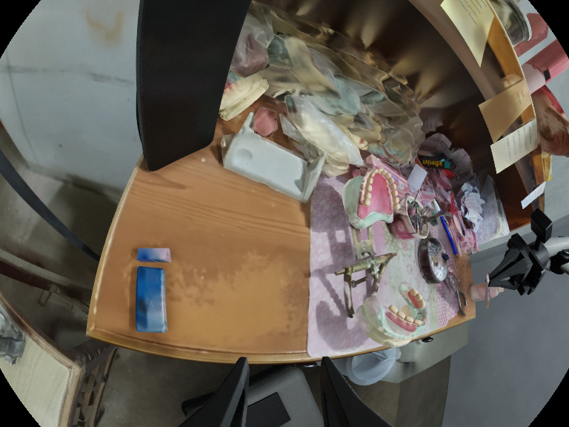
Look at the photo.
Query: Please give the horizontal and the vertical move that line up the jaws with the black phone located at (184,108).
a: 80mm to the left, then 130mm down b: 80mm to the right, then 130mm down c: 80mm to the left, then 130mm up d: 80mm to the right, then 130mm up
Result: c
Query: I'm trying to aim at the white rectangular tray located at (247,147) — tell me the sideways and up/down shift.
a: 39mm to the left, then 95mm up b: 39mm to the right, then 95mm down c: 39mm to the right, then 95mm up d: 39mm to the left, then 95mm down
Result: a
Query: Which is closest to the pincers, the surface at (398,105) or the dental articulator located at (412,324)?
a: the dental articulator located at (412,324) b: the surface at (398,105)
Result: a
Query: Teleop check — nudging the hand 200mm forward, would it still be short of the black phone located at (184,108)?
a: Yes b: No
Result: b
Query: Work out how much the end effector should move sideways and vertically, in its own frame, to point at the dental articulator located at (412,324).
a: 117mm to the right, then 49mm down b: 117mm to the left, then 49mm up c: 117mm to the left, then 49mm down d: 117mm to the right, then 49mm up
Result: a
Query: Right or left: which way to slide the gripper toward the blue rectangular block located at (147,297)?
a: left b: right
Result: a
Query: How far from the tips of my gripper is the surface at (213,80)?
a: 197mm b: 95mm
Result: a
